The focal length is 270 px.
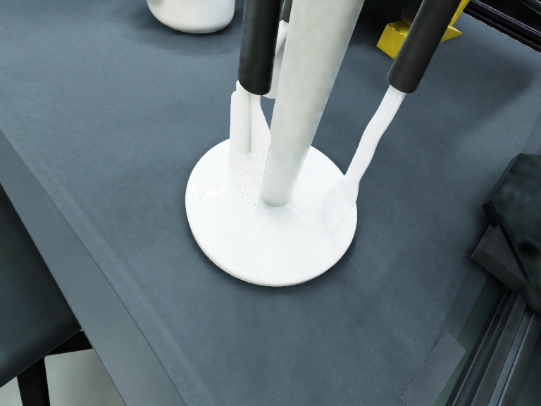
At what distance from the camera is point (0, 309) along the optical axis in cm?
31.9

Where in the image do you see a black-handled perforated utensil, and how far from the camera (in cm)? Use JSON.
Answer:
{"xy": [263, 39], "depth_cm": 8.3}

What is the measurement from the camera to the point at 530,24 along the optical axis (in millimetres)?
485

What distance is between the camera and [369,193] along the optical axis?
245 mm

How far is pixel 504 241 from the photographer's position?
8.17 inches

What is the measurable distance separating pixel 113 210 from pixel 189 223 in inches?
2.33

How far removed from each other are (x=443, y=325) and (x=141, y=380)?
0.662 feet

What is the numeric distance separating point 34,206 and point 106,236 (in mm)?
58

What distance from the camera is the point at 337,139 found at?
10.86 inches

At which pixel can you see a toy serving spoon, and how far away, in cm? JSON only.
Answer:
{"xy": [441, 11], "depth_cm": 8.7}

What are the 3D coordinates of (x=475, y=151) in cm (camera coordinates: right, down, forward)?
(23.0, -5.7, 30.1)

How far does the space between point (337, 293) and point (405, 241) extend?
80 mm

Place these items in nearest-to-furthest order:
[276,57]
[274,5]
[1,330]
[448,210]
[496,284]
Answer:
1. [274,5]
2. [276,57]
3. [496,284]
4. [448,210]
5. [1,330]

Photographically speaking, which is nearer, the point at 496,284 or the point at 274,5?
the point at 274,5

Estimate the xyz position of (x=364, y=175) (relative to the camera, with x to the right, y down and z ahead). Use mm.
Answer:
(90, -27, 256)

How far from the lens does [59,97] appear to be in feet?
0.81

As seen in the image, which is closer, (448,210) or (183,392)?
(183,392)

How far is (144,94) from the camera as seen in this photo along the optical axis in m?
0.27

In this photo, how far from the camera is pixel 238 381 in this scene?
15.6cm
